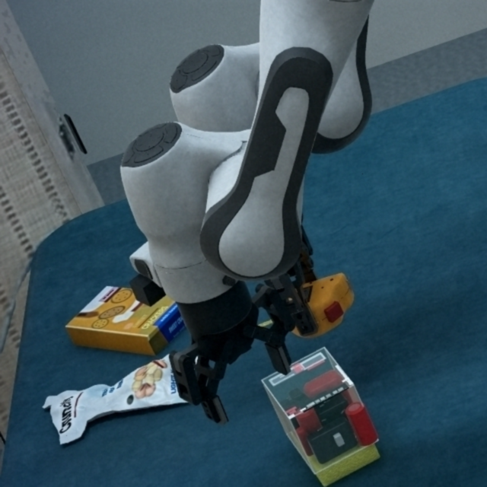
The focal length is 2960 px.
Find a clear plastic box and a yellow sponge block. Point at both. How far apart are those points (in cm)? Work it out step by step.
Clear plastic box: pixel (338, 416), depth ≈ 319.9 cm
Yellow sponge block: pixel (370, 450), depth ≈ 323.0 cm
Difference in the image plane ≈ 5.2 cm
Depth difference = 323.0 - 319.9 = 3.1 cm
Straight-line distance = √(difference in the image plane² + depth difference²) = √(5.2² + 3.1²) = 6.1 cm
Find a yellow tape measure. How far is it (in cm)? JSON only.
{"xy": [320, 297], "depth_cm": 332.4}
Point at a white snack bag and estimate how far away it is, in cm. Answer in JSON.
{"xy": [145, 383], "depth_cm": 349.4}
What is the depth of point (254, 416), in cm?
340.1
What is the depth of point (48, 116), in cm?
395.9
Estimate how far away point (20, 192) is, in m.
3.979
